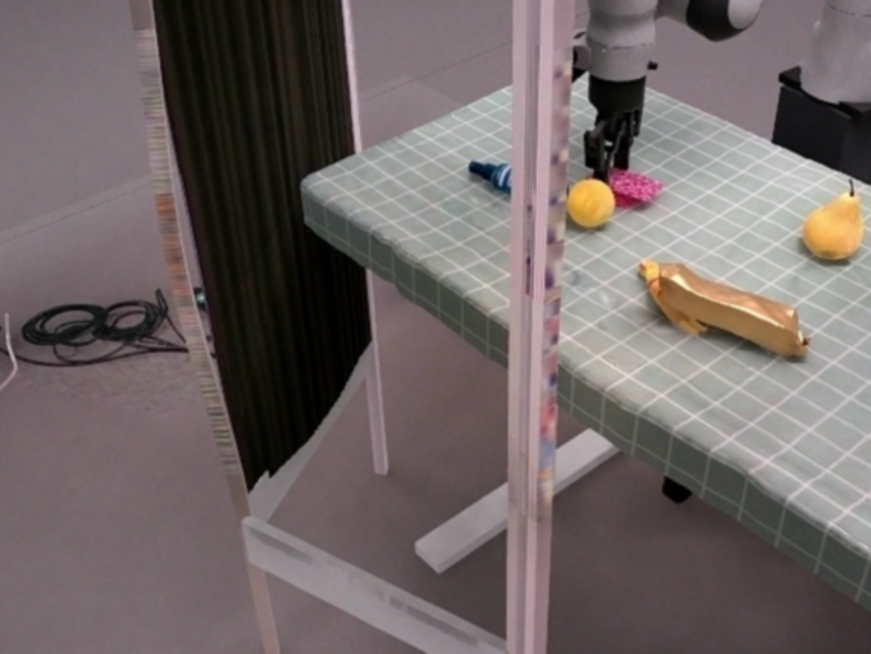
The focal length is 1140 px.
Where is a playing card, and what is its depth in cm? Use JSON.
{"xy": [617, 176], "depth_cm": 159.3}
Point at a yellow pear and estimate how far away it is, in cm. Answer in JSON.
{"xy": [826, 241], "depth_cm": 143.7}
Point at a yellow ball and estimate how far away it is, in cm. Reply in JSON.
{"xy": [584, 209], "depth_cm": 149.4}
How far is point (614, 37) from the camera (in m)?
1.418
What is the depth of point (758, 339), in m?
1.308
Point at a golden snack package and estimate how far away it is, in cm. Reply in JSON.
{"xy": [688, 289], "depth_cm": 131.2}
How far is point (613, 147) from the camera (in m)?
1.521
